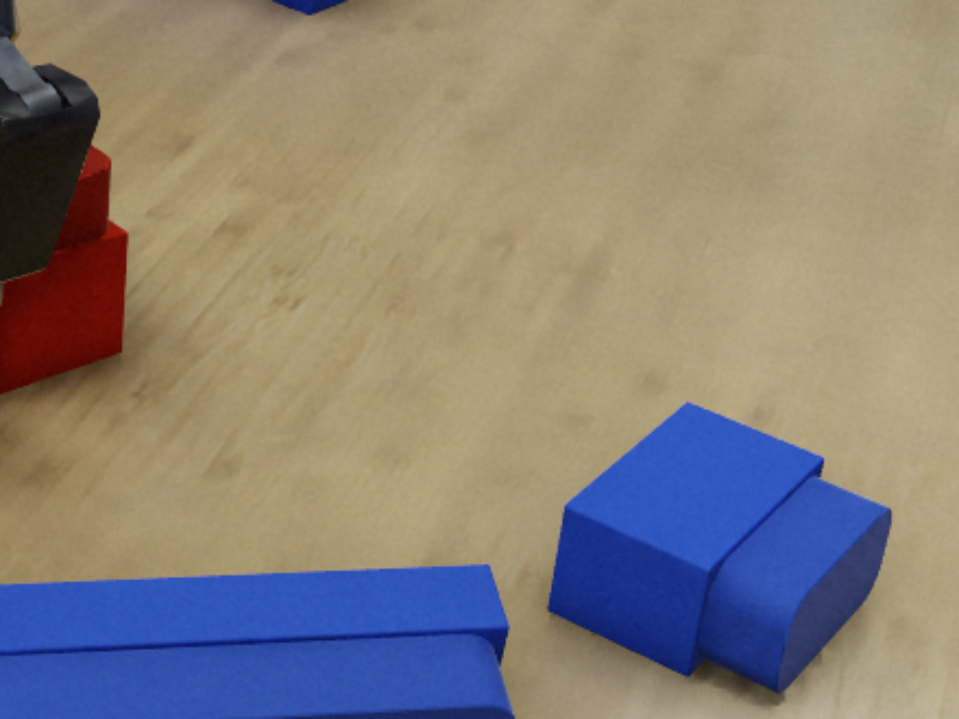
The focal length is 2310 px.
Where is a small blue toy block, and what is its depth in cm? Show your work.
Location: (639, 561)
Edge pixels: (586, 487), (854, 614)
Apparent span = √((854 - 586)² + (614 - 487)²) = 297 px
True span ≈ 7.3 cm
Depth = focal length · true span / apparent span = 2310 · 7.3 / 297 = 56.8 cm
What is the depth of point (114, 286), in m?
0.633
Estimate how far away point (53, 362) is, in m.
0.630
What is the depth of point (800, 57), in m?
0.881
